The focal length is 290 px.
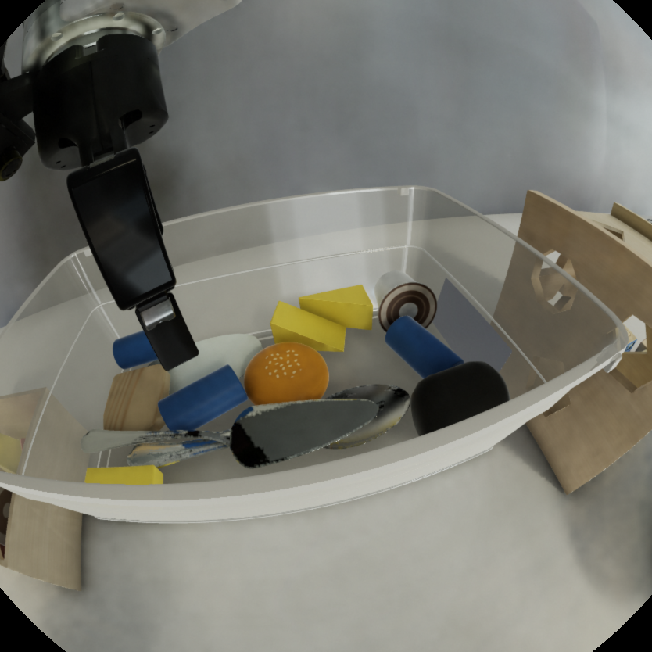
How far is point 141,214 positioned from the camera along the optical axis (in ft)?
0.271

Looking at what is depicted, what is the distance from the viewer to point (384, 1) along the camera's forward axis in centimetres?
21.0

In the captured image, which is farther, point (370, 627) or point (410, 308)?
point (410, 308)

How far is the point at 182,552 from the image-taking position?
123 mm

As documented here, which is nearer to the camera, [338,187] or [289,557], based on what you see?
[289,557]

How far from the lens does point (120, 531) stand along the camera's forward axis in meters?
0.126

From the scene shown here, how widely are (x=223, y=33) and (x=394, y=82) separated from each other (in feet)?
0.776

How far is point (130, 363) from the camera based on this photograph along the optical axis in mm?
214

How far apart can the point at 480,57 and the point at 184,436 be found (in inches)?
24.03

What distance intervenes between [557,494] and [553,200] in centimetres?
18.4

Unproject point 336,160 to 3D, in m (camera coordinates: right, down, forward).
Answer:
(0.014, -0.227, 0.359)

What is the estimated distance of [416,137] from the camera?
361 mm

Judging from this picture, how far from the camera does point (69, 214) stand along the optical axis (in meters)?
0.276

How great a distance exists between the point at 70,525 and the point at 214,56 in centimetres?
46.8

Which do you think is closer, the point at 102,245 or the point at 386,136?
the point at 102,245

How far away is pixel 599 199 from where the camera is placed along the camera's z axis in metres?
0.556

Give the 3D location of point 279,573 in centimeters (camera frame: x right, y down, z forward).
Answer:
(-2.5, 13.4, 11.8)
